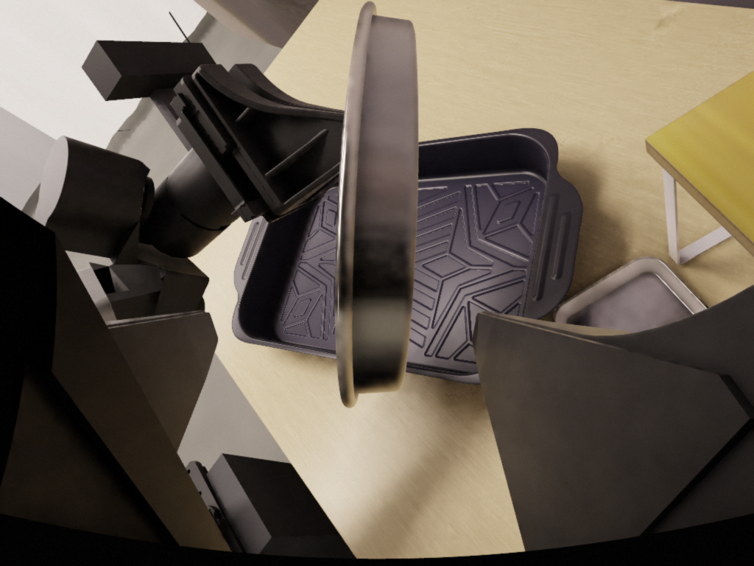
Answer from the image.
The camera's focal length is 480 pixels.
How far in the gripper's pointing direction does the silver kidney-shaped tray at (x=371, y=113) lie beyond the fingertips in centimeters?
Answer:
3.8 centimetres
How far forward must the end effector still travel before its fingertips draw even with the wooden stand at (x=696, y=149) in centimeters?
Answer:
18.9 centimetres
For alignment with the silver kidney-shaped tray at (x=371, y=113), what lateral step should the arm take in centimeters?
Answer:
Right 0.8 centimetres
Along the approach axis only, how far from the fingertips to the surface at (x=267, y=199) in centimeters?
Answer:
17.2 centimetres
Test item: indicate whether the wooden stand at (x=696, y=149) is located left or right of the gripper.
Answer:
Right
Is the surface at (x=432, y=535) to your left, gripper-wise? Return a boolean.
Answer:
False
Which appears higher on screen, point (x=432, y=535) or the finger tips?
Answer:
The finger tips
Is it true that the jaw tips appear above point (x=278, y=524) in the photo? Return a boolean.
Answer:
True
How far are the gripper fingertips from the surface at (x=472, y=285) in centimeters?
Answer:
42.1 centimetres
